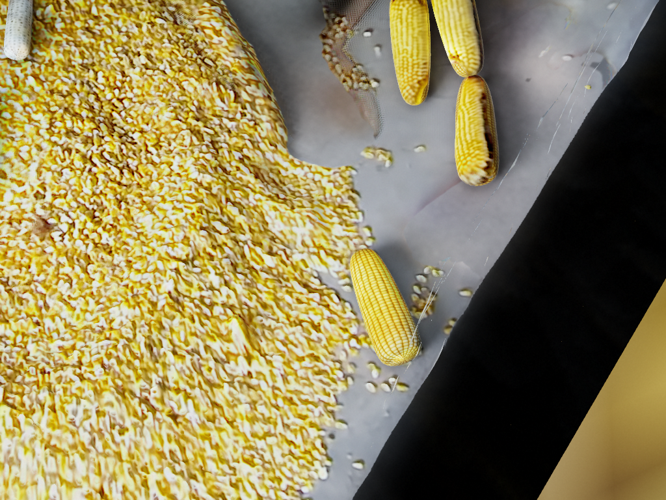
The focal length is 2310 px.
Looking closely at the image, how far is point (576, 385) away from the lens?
2878 millimetres

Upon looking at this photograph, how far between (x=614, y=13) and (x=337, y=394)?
0.713 metres

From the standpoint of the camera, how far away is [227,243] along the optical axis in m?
2.870

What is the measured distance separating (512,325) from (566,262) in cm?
12.3

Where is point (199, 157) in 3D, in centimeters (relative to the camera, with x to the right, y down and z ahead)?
(-16.7, -11.6, 290.7)

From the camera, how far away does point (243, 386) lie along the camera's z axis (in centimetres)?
280.8

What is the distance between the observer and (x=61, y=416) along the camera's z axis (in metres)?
2.704

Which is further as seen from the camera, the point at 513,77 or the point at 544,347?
the point at 513,77

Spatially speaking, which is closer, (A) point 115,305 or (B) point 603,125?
(A) point 115,305

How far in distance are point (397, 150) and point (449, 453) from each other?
43.6cm

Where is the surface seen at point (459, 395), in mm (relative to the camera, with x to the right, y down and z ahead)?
(156, 179, 2852)

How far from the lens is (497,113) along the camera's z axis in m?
3.066

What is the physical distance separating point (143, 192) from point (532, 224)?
507 millimetres

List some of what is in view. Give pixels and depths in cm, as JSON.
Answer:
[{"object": "yellow corn ear", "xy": [467, 144], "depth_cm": 297.8}, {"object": "white shelled cob", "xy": [20, 27], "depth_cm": 292.6}]

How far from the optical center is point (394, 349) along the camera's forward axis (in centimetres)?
282.5

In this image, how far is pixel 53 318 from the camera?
2.788 m

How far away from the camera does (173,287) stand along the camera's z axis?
2807 millimetres
